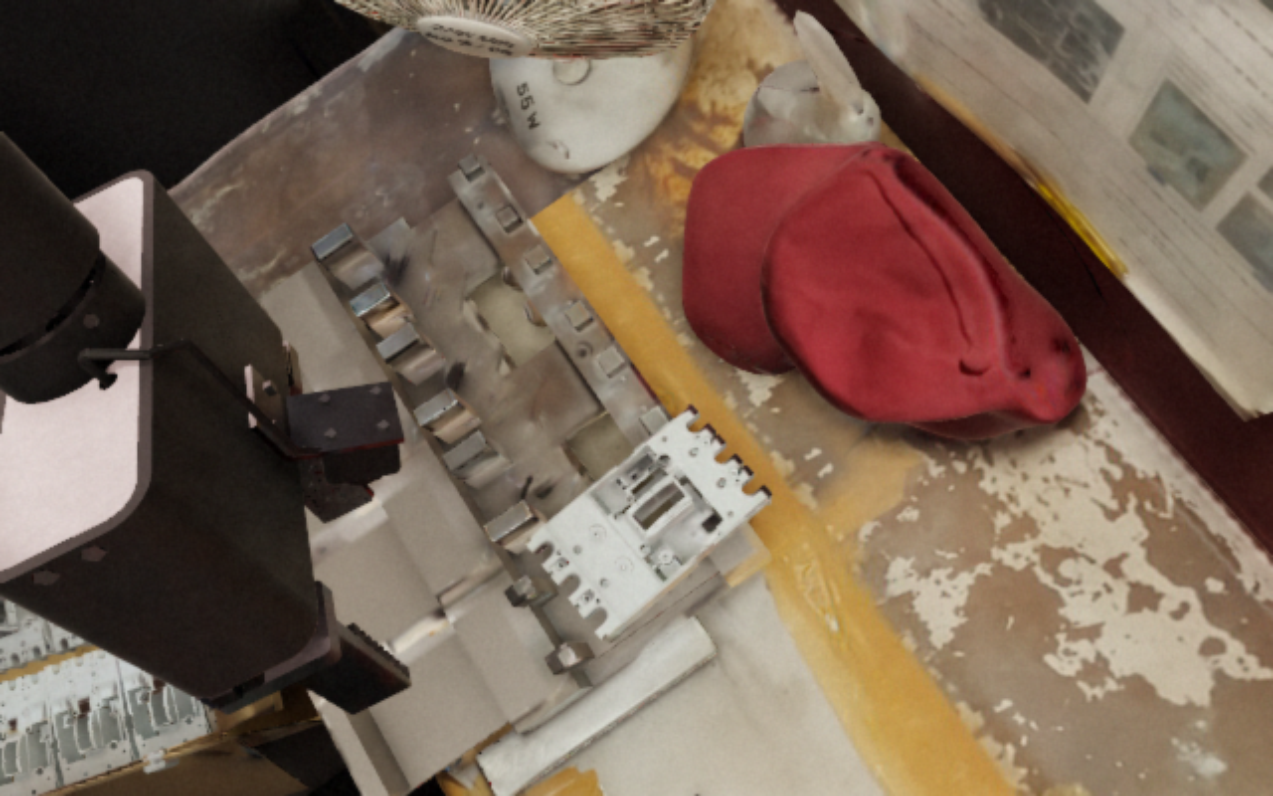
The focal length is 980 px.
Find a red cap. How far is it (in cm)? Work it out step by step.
Position in the image: (890, 319)
Endpoints: (688, 202), (1085, 373)
Size in the image = sqrt((1085 - 688)^2 + (373 - 202)^2) = 432 px
Actual size: about 26.7 cm
Depth = focal length * actual size / size in the image = 980 * 26.7 / 432 = 60.6 cm
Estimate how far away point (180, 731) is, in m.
0.96
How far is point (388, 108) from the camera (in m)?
0.80
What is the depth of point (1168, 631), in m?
0.62
